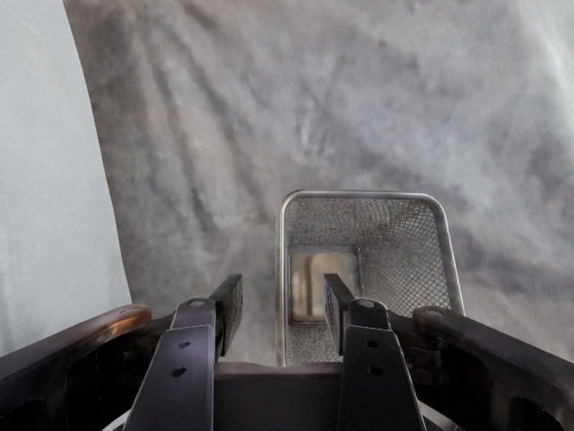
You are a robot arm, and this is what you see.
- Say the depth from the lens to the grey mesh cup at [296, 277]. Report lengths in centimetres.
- 22.0 centimetres
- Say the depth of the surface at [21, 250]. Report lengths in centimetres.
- 10.3 centimetres
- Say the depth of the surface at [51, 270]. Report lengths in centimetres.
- 11.5 centimetres
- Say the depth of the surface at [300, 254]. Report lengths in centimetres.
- 22.5 centimetres
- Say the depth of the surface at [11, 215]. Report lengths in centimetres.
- 10.3 centimetres
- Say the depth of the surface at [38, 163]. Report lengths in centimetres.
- 12.1 centimetres
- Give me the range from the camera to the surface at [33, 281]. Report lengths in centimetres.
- 10.6 centimetres
